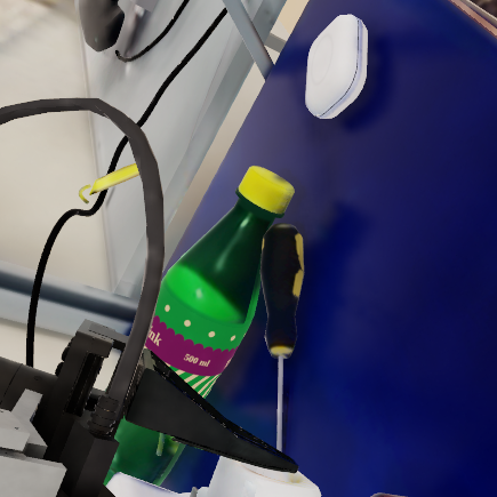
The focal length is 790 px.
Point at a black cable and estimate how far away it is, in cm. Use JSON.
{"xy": [105, 179], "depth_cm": 50.6}
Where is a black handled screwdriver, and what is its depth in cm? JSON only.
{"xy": [280, 258], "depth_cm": 45.1}
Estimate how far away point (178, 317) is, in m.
0.468
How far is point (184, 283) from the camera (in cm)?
46.7
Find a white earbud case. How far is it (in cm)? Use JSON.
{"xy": [328, 75], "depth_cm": 45.9}
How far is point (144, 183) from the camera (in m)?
0.239
